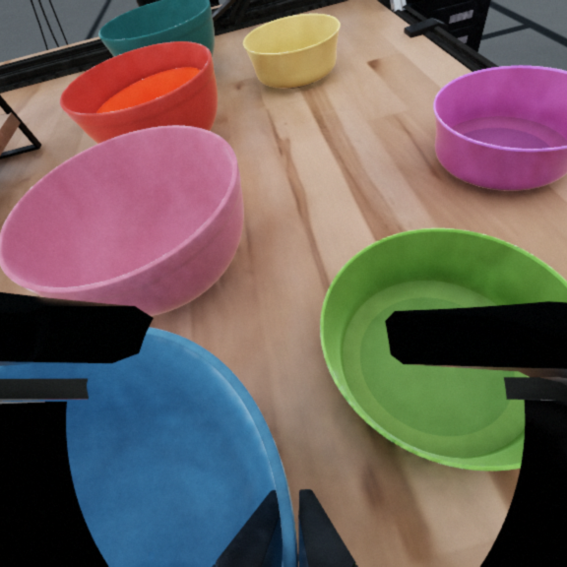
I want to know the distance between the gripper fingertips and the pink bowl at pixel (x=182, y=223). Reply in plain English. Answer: Straight-line range from the fingertips to the pink bowl at pixel (x=182, y=223): 0.229 m.
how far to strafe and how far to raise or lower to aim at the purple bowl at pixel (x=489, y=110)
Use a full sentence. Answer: To point right at the purple bowl at pixel (x=489, y=110), I need to shift 0.173 m right and 0.213 m up.
